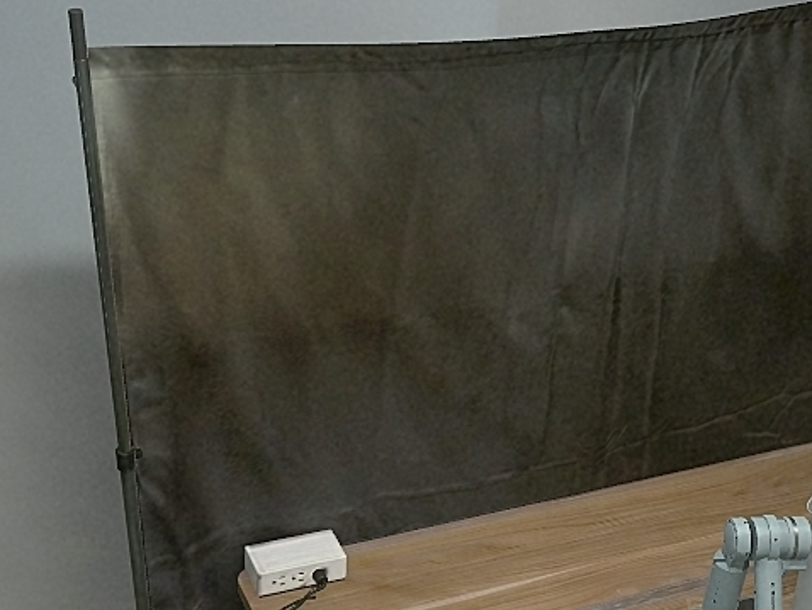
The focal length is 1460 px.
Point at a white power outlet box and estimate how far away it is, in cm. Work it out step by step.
Position in the image: (269, 575)
Opposite edges: (256, 590), (346, 572)
Span in the image = √((346 - 256)² + (590 - 572)²) = 92 px
Real span ≈ 14.1 cm
Distance = focal length × real span / span in the image = 1460 × 14.1 / 92 = 223.8 cm
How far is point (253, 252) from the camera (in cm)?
190.5
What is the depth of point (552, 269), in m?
2.182
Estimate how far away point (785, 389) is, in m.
2.604
